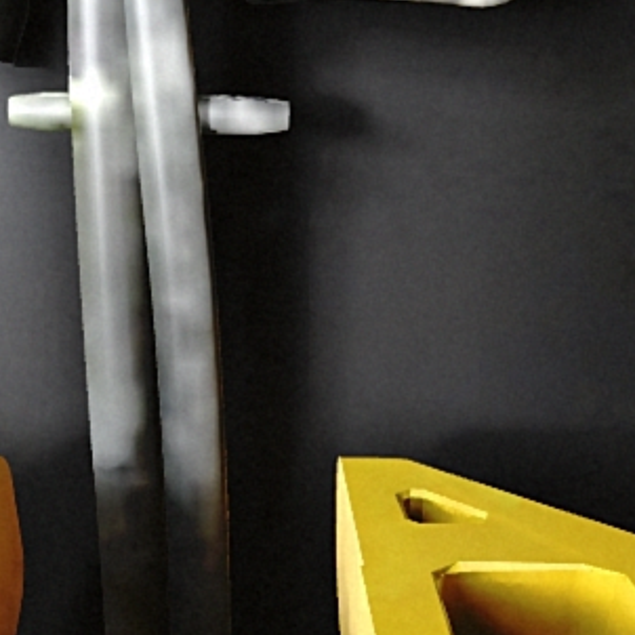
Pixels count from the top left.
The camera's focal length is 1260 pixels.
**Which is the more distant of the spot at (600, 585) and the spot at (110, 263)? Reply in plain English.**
I think the spot at (110, 263).

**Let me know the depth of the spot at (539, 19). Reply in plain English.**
I'd say 10.4cm.

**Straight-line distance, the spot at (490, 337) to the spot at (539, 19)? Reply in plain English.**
Close to 2.7cm.

